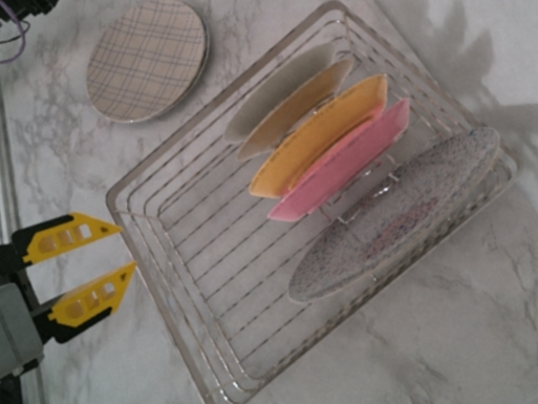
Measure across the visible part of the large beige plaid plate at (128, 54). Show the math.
Actual size ≈ 24.2 cm
Edge pixels: (95, 110), (193, 11)
Size in the image = √((193 − 95)² + (110 − 11)²) = 139 px
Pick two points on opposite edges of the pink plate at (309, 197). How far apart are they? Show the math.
Actual size ≈ 16.8 cm
Edge pixels: (279, 220), (408, 110)
Size in the image = √((408 − 279)² + (220 − 110)²) = 170 px
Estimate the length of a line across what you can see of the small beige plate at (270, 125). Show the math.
Actual size ≈ 17.6 cm
Edge pixels: (238, 161), (353, 60)
Size in the image = √((353 − 238)² + (161 − 60)²) = 153 px
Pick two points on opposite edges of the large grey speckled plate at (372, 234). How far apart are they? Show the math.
Actual size ≈ 22.8 cm
Edge pixels: (293, 302), (496, 131)
Size in the image = √((496 − 293)² + (302 − 131)²) = 265 px
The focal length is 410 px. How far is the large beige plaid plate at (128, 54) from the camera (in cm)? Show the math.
Depth = focal length × actual size ÷ size in the image = 410 × 24.2 ÷ 139 = 71.4 cm
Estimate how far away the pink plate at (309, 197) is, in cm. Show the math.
Depth = focal length × actual size ÷ size in the image = 410 × 16.8 ÷ 170 = 40.5 cm
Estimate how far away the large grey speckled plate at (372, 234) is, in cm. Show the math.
Depth = focal length × actual size ÷ size in the image = 410 × 22.8 ÷ 265 = 35.3 cm
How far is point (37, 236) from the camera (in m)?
0.275
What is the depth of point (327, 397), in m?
0.477
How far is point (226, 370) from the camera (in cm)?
52.4
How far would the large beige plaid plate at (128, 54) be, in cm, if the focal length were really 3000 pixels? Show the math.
Depth = focal length × actual size ÷ size in the image = 3000 × 24.2 ÷ 139 = 522.3 cm
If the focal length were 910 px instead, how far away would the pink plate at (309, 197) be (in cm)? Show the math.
Depth = focal length × actual size ÷ size in the image = 910 × 16.8 ÷ 170 = 89.9 cm
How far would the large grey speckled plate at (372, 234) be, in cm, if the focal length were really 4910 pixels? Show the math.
Depth = focal length × actual size ÷ size in the image = 4910 × 22.8 ÷ 265 = 422.4 cm
